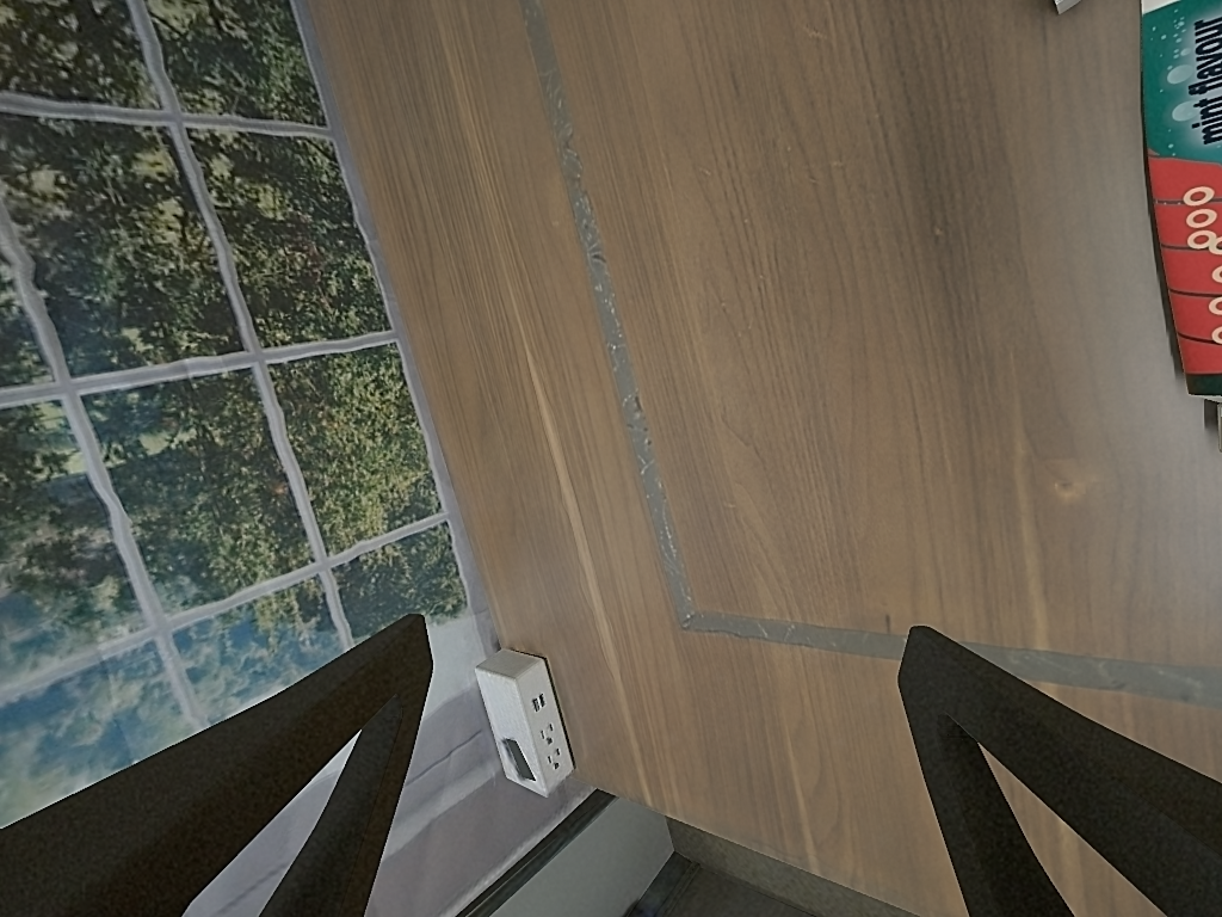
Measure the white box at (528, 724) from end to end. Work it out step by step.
Real size ≈ 15.5 cm
Opposite edges: (506, 649), (549, 796)
Size in the image = √((549 − 506)² + (796 − 649)²) = 153 px
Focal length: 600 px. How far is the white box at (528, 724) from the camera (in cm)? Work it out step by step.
Distance from the camera = focal length × real size / size in the image = 600 × 15.5 / 153 = 60.8 cm
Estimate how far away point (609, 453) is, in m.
0.501
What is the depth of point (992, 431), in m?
0.323
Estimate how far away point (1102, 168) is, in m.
0.268
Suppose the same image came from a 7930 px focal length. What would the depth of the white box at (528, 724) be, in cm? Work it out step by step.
Distance from the camera = focal length × real size / size in the image = 7930 × 15.5 / 153 = 803.4 cm
